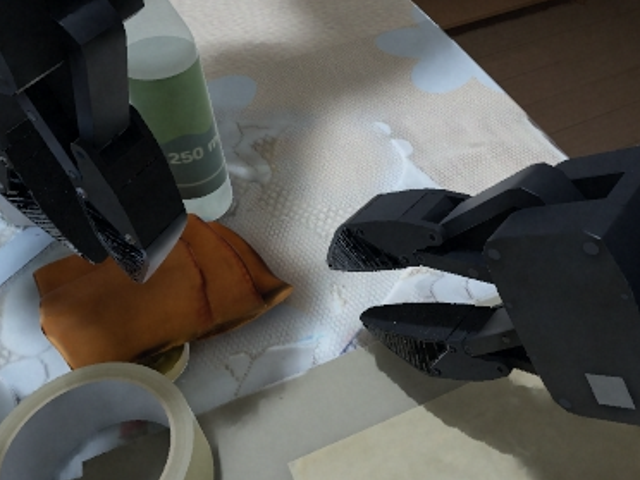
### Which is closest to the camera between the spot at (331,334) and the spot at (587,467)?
The spot at (587,467).

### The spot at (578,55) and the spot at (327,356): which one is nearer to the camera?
The spot at (327,356).

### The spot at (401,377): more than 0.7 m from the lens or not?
No.

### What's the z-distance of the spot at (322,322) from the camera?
Approximately 0.386 m.

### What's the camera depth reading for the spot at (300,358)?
Approximately 0.370 m.

